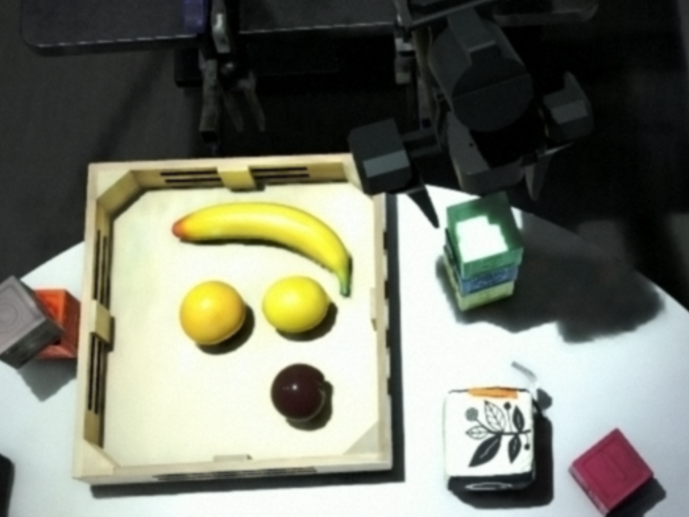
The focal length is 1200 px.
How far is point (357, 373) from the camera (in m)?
1.133
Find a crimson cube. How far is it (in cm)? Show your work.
Location: (602, 486)
Opposite edges: (590, 447), (628, 494)
Apparent size = sqrt((628 - 590)**2 + (494 - 447)**2) = 60 px
Real size ~ 5.3 cm
Depth = focal length * real size / apparent size = 1200 * 5.3 / 60 = 106.0 cm
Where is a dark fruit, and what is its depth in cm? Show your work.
Location: (307, 395)
Opposite edges: (297, 363), (297, 420)
Apparent size = 420 - 363 = 57 px
Real size ~ 5.2 cm
Depth = focal length * real size / apparent size = 1200 * 5.2 / 57 = 109.5 cm
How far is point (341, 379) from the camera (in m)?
1.131
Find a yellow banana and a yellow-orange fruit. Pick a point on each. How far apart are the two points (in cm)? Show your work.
Yellow banana: pixel (224, 220), depth ~ 114.2 cm
Yellow-orange fruit: pixel (211, 300), depth ~ 109.3 cm
Gap in the image plane ~ 7.3 cm
Depth gap = 114.2 - 109.3 = 4.9 cm
Distance = sqrt(gap in the image plane**2 + depth gap**2) = sqrt(7.3**2 + 4.9**2) = 8.8 cm
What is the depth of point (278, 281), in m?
1.118
